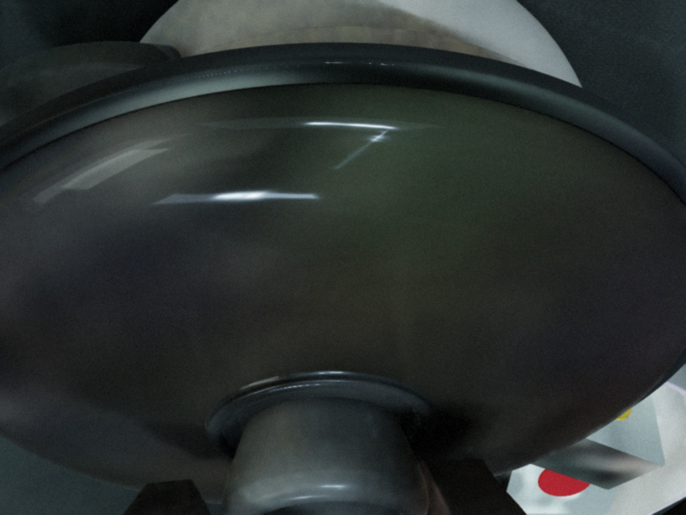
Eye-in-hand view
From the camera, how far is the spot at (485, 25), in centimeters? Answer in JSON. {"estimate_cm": 14.0}
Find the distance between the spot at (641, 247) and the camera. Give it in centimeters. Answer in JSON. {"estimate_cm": 9.7}
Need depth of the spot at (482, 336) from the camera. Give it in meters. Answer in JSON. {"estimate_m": 0.103}
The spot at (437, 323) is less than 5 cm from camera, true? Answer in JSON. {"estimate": false}
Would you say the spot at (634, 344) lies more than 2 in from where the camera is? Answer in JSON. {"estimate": true}
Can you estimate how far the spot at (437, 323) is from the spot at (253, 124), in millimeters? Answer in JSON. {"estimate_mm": 35}
